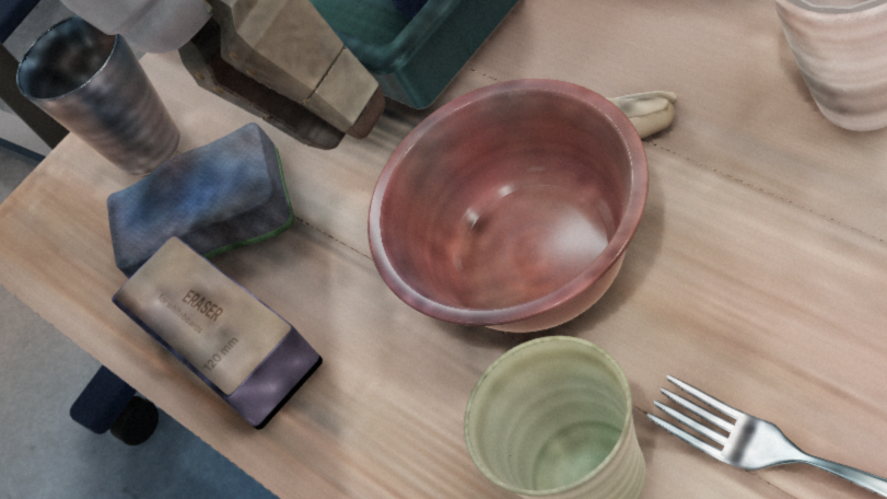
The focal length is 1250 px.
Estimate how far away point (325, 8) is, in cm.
91.0
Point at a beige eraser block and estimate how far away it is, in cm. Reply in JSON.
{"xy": [216, 339], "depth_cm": 72.1}
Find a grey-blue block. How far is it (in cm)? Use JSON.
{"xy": [251, 196], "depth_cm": 78.9}
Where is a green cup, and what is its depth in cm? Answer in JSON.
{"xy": [572, 452], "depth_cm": 65.2}
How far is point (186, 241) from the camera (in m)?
0.796
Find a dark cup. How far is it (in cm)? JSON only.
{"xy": [90, 68], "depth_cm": 86.5}
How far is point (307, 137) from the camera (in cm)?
70.0
